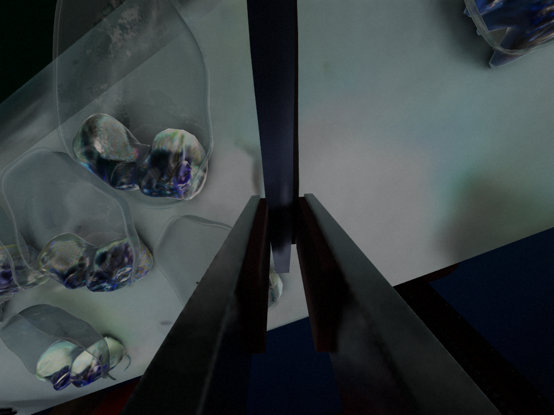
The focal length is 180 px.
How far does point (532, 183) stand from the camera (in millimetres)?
186

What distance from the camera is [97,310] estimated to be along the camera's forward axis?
9.92 inches

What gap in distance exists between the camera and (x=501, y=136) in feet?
0.555

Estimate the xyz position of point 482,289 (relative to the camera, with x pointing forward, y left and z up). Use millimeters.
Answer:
(1215, -1377, -553)

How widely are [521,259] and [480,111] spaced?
1.699 metres

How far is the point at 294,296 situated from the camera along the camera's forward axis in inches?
9.56

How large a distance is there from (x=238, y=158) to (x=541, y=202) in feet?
1.060

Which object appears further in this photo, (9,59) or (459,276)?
(459,276)

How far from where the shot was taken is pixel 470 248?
215mm

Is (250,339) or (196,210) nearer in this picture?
(250,339)

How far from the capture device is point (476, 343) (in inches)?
17.51

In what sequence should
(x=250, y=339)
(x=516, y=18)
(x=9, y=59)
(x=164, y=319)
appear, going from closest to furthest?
(x=250, y=339) → (x=516, y=18) → (x=9, y=59) → (x=164, y=319)

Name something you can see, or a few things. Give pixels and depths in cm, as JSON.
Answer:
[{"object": "clear plastic package", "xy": [116, 121], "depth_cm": 14.3}, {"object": "dark narrow strip", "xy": [269, 36], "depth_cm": 4.9}]

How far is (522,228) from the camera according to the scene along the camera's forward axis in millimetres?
205

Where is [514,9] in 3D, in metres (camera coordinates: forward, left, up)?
(0.117, -0.153, 0.128)

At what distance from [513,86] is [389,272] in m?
0.208

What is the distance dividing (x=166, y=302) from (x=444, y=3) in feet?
1.342

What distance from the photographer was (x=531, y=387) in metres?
0.353
